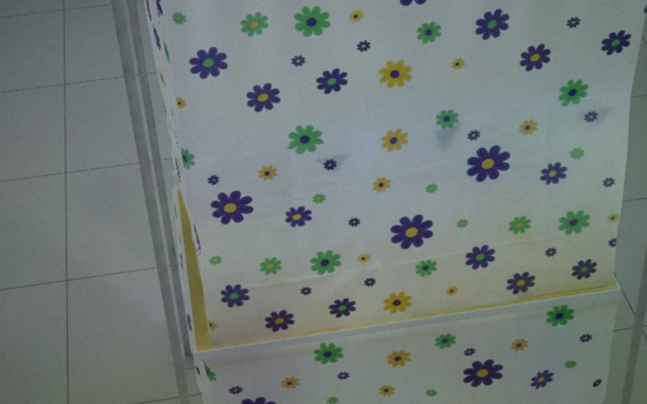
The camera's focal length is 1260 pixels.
How much distance separates the camera from the spot at pixel (122, 32), in centimeters? No need to be exact. 232
From the viewpoint of this shot, is the spot at pixel (156, 234) under 180 centimeters away? Reply YES or NO. NO
Find which of the spot at pixel (127, 73) and the spot at pixel (646, 289) lies farther from the camera. spot at pixel (646, 289)
Assess if the spot at pixel (640, 328) is at a larger distance from the camera than the spot at pixel (136, 127). Reply YES or NO. YES
